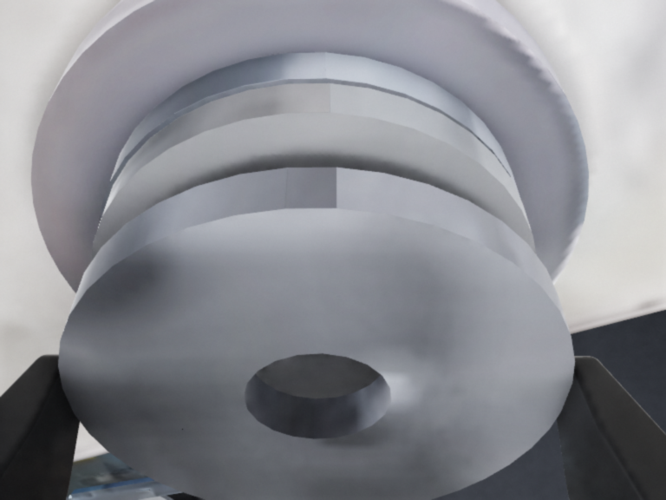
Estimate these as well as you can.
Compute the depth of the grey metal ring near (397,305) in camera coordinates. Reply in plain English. Maybe 90 mm.
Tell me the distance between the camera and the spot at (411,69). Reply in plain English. 107 mm or so.
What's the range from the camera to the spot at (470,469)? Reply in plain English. 119 mm from the camera.
